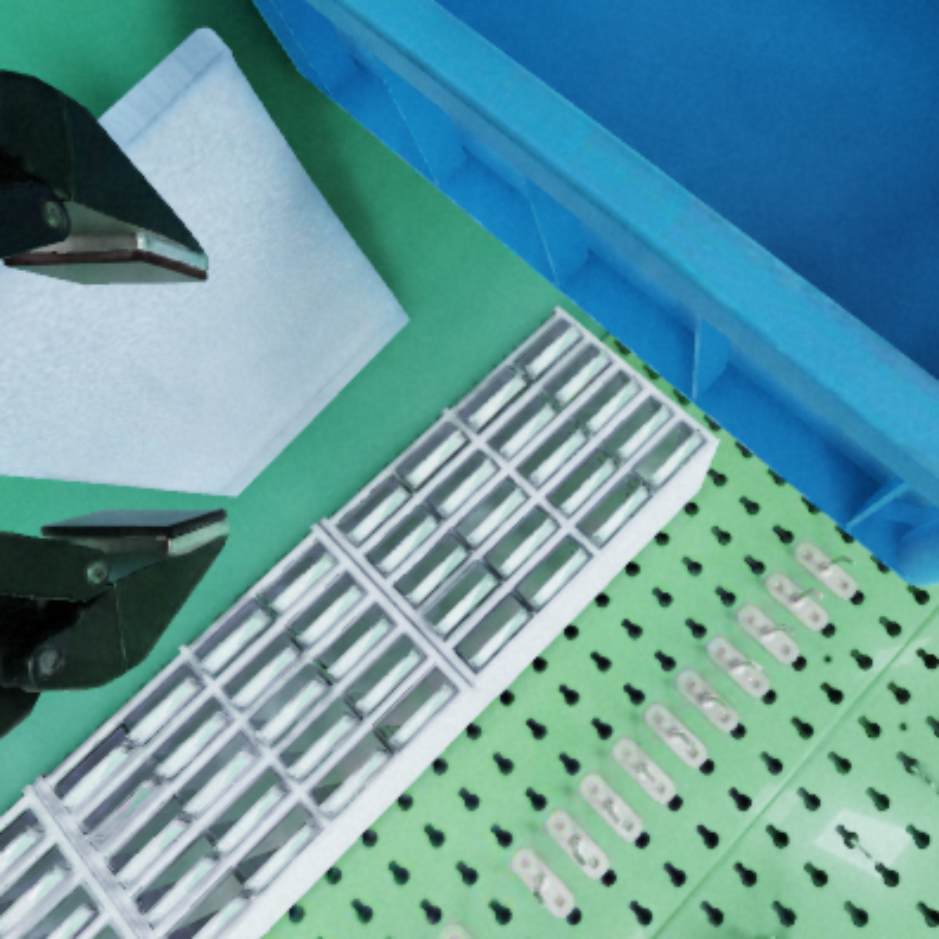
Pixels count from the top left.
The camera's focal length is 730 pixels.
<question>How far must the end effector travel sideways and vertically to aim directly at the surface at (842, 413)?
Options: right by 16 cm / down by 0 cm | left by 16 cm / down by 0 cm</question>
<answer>right by 16 cm / down by 0 cm</answer>
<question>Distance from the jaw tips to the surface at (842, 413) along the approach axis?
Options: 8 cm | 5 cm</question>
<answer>5 cm</answer>
